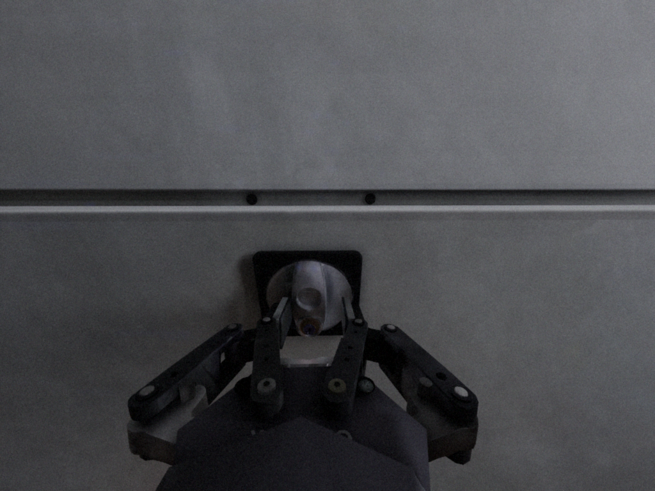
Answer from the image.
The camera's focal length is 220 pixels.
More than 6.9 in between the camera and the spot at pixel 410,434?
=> no
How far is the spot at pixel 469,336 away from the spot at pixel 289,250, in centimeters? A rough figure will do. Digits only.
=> 20
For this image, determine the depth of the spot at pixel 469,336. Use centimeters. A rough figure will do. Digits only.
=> 22
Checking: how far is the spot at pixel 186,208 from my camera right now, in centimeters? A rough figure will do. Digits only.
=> 16
